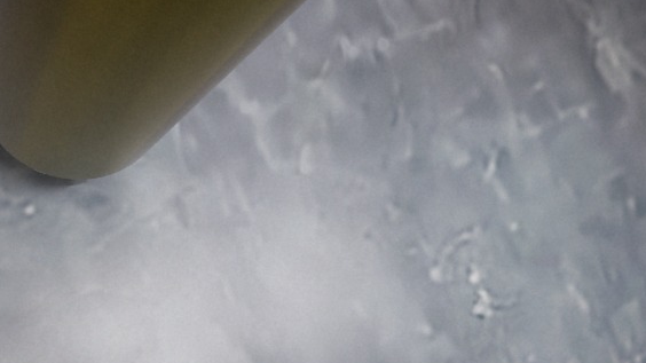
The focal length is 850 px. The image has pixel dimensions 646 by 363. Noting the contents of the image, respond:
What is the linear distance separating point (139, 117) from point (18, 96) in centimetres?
3.7

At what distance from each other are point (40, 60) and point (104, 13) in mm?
45

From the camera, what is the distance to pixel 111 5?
0.476ft

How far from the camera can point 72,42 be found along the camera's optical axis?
0.552ft

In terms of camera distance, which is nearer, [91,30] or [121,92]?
[91,30]

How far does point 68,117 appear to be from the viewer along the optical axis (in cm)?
21.6

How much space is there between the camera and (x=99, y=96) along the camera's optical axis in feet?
0.64

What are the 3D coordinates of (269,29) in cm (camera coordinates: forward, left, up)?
(16.5, 1.0, 3.0)

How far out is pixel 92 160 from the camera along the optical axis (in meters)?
0.26

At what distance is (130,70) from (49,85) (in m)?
0.04

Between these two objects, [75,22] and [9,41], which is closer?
[75,22]

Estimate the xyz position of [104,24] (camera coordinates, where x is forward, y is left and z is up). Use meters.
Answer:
(0.154, 0.040, 0.028)

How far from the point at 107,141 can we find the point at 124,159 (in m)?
0.04

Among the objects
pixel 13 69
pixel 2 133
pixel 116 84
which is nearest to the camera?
pixel 116 84

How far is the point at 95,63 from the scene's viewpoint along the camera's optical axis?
17.3 cm

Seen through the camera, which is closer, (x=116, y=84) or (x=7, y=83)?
(x=116, y=84)

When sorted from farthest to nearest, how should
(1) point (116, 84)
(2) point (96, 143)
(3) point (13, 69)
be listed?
(2) point (96, 143)
(3) point (13, 69)
(1) point (116, 84)

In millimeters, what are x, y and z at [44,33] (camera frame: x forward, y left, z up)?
(173, 57, 30)

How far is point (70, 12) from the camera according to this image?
0.511 ft

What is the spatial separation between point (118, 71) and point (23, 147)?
10.5 cm

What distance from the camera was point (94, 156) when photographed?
9.98 inches

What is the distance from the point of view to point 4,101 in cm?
23.8
